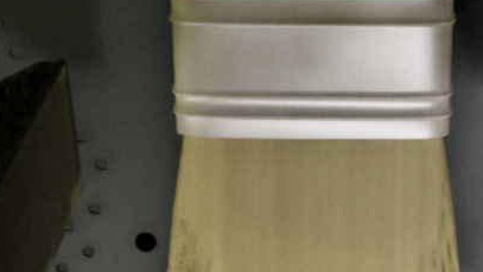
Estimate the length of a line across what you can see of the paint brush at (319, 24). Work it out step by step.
Physical size ≈ 5.1 cm
Edge pixels: (172, 23), (452, 26)
Size in pixels = √((452 - 172)² + (26 - 23)²) = 280 px
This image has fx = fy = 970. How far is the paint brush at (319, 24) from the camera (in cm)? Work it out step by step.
Distance from the camera = focal length · physical size / size in pixels = 970 · 5.1 / 280 = 17.7 cm
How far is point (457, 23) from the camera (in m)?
0.189
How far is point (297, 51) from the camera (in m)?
0.177
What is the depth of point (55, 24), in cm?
19.0
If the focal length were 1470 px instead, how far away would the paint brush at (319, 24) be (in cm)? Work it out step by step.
Distance from the camera = focal length · physical size / size in pixels = 1470 · 5.1 / 280 = 26.8 cm
